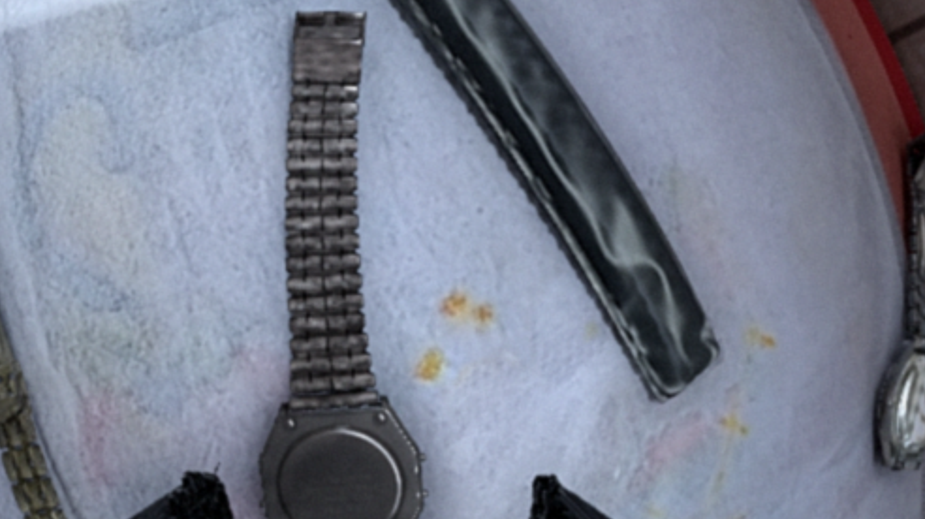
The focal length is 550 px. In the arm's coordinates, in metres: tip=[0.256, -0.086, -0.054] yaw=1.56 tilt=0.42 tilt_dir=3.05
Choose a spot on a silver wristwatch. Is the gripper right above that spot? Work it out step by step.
Silver wristwatch: pixel (331, 471)
Where the gripper would land: (374, 479)
Error right in the picture ≈ -0.009 m
Error up in the picture ≈ 0.002 m
Picture right, in the arm's axes = (cos(yaw), sin(yaw)) = (cos(1.56), sin(1.56)) = (0.011, 1.000)
Picture up, in the arm's axes = (-sin(yaw), cos(yaw)) = (-1.000, 0.011)
Move = error right × picture right + error up × picture up = -0.009 × (0.011, 1.000) + 0.002 × (-1.000, 0.011) = (-0.002, -0.009) m
New position = tip + move = (0.256, -0.086) + (-0.002, -0.009) = (0.254, -0.095) m
Length of the move = √((-0.002)² + (-0.009)²) = 0.009 m
Lined up (within 0.02 m)? 0.009 < 0.02, so yes
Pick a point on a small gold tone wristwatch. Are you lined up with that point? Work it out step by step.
Small gold tone wristwatch: pixel (2, 408)
Where the gripper would land: (374, 479)
Error right in the picture ≈ -0.090 m
Error up in the picture ≈ 0.008 m
Picture right, in the arm's axes = (cos(yaw), sin(yaw)) = (cos(1.56), sin(1.56)) = (0.011, 1.000)
Picture up, in the arm's axes = (-sin(yaw), cos(yaw)) = (-1.000, 0.011)
Move = error right × picture right + error up × picture up = -0.090 × (0.011, 1.000) + 0.008 × (-1.000, 0.011) = (-0.009, -0.090) m
New position = tip + move = (0.256, -0.086) + (-0.009, -0.090) = (0.247, -0.176) m
Length of the move = √((-0.009)² + (-0.090)²) = 0.090 m
Lined up (within 0.02 m)? 0.090 ≥ 0.02, so no
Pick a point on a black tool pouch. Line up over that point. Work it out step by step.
Black tool pouch: pixel (583, 172)
Where the gripper would land: (374, 479)
Error right in the picture ≈ 0.043 m
Error up in the picture ≈ 0.065 m
Picture right, in the arm's axes = (cos(yaw), sin(yaw)) = (cos(1.56), sin(1.56)) = (0.011, 1.000)
Picture up, in the arm's axes = (-sin(yaw), cos(yaw)) = (-1.000, 0.011)
Move = error right × picture right + error up × picture up = 0.043 × (0.011, 1.000) + 0.065 × (-1.000, 0.011) = (-0.065, 0.044) m
New position = tip + move = (0.256, -0.086) + (-0.065, 0.044) = (0.191, -0.042) m
Length of the move = √((-0.065)² + 0.044²) = 0.078 m
Lined up to begin with (within 0.02 m)? 0.078 ≥ 0.02, so no
